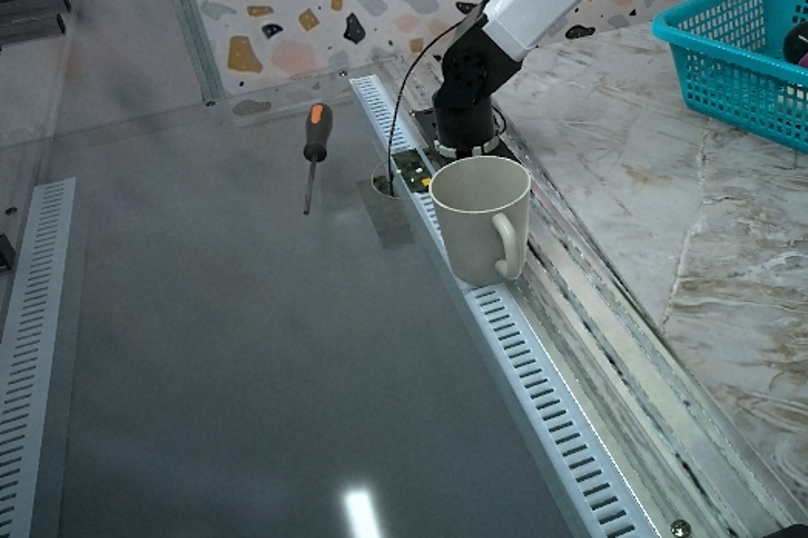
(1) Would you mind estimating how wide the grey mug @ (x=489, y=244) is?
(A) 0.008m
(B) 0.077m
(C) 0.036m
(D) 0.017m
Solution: B
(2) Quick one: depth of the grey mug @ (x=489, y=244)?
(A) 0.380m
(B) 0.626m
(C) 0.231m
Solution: B
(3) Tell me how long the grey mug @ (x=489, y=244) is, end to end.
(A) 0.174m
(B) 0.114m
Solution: B
